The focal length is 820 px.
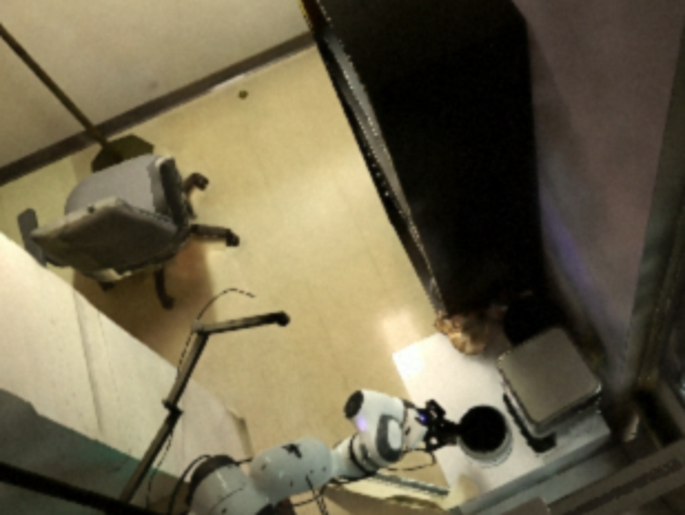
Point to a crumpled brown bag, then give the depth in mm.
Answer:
(455, 327), 2398 mm

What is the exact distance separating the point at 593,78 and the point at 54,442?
150.1cm

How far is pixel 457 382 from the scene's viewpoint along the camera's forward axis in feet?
7.80

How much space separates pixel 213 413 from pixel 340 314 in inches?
26.42

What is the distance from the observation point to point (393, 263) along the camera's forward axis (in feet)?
11.60

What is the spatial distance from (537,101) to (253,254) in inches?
88.36

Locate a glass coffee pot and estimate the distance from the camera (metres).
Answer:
(495,433), 2.068 metres

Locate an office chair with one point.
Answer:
[136, 209]

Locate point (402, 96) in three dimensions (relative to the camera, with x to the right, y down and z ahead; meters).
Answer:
(0.112, -0.299, 1.508)

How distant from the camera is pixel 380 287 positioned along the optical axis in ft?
11.48

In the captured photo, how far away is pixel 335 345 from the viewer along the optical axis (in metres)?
3.44

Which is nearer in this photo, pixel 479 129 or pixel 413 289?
pixel 479 129

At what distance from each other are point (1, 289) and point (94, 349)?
1.382 ft

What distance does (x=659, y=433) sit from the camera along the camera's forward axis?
2168 millimetres

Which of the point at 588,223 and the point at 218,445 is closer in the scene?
the point at 588,223

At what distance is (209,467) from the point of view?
1.70m

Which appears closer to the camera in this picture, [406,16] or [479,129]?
[406,16]

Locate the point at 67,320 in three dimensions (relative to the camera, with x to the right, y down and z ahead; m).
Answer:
(-0.718, 0.164, 2.243)

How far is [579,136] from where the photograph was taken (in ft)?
4.84

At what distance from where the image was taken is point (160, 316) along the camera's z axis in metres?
3.70
